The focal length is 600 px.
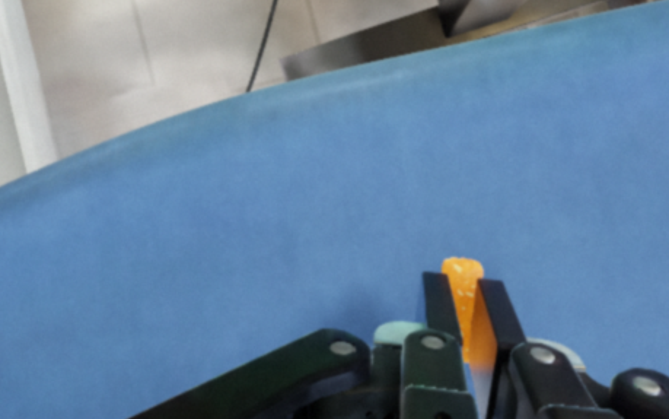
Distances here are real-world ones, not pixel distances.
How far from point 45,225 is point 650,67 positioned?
0.226 metres

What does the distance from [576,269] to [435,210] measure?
2.11 inches

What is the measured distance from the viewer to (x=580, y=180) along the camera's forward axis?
212 mm

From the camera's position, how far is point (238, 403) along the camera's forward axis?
99 millimetres

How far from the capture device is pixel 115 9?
1115mm

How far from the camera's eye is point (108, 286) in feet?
0.729

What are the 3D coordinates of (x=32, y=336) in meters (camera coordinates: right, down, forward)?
(-0.106, 0.043, 0.224)

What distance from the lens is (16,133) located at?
1047mm

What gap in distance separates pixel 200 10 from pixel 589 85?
1014 mm

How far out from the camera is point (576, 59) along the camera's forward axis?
0.211m

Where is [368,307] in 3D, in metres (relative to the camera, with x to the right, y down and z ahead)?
(0.012, 0.033, 0.217)

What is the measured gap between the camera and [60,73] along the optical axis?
1.131 meters

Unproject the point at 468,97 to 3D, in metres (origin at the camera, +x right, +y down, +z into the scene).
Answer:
(0.049, -0.042, 0.213)

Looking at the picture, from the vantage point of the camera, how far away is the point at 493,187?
0.700 feet

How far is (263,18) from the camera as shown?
43.35 inches

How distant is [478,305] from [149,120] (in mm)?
1062
